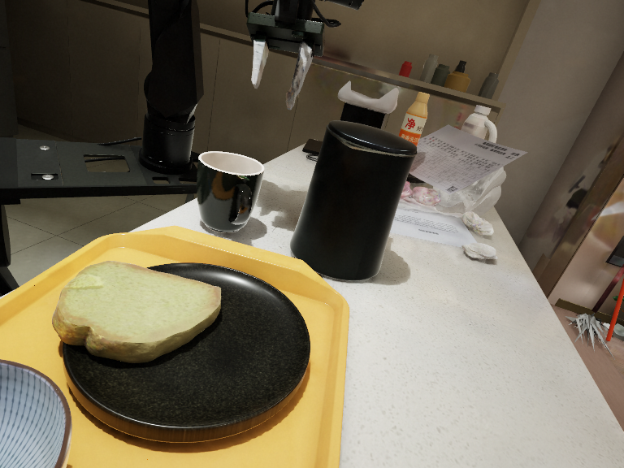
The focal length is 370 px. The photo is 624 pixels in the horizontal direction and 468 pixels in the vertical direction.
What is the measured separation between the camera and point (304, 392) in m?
0.315

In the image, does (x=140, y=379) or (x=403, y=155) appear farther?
(x=403, y=155)

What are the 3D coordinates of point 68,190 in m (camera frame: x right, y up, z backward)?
(-0.347, 0.062, -0.528)

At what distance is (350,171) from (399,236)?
0.284m

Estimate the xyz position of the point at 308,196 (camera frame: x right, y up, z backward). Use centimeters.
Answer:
(-0.5, 5.1, -49.5)

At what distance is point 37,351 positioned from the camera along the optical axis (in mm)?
289

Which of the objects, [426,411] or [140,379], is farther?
[426,411]

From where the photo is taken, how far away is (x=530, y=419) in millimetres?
353

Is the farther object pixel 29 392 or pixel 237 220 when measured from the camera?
pixel 237 220

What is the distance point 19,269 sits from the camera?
62.58 inches

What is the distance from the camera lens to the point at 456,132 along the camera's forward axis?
104.1cm

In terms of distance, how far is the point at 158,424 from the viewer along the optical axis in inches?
9.39

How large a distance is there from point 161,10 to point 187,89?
4.17 inches

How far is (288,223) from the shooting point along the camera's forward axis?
2.036 feet

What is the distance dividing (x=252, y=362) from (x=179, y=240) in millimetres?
190

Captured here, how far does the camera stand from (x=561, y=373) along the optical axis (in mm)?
429

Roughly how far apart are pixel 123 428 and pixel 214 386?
0.224 ft
